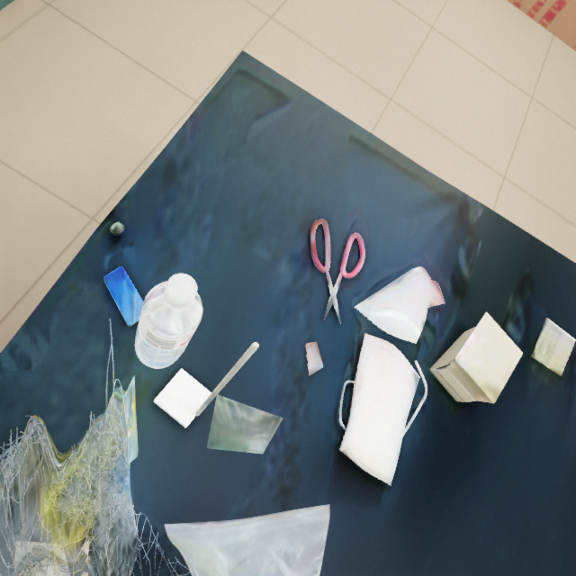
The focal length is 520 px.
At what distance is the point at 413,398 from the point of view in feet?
2.682

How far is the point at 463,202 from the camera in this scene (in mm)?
1021

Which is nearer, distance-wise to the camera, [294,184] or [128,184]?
[294,184]

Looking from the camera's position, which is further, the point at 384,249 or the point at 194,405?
the point at 384,249

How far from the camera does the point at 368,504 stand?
72.9 centimetres

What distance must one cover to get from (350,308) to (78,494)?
469 millimetres

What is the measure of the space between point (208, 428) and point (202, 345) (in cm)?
11.6

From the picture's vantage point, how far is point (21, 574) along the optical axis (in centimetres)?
56.2

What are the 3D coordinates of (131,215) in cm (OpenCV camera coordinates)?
(-23.4, -10.9, 77.6)

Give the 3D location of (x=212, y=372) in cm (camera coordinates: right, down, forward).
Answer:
(-10.5, 11.8, 72.7)

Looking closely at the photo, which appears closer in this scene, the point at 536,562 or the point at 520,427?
the point at 536,562

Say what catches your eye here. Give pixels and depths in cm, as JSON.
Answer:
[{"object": "white face mask", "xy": [368, 450], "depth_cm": 74.5}, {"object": "clear water bottle", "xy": [162, 342], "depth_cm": 58.2}, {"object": "small blue block", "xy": [133, 310], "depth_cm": 71.1}]

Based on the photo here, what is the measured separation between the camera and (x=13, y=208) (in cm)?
148.9

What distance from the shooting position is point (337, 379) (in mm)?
787

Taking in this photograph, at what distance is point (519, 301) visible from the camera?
3.185ft

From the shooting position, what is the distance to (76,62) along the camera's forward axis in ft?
5.730

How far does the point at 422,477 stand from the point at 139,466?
41.0 centimetres

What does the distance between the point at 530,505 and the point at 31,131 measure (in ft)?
5.357
